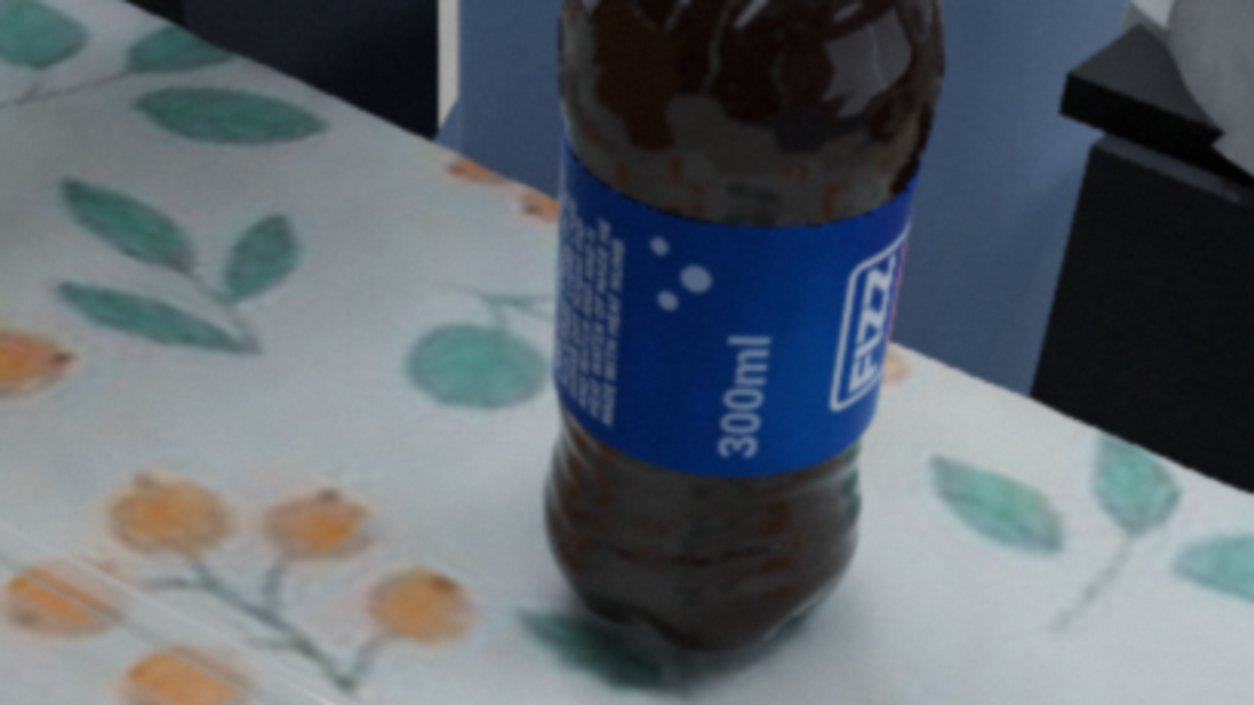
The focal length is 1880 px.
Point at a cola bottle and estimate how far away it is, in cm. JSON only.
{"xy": [722, 139], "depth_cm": 26.1}
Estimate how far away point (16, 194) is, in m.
0.43
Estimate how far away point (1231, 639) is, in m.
0.35
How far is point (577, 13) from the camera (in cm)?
26.8
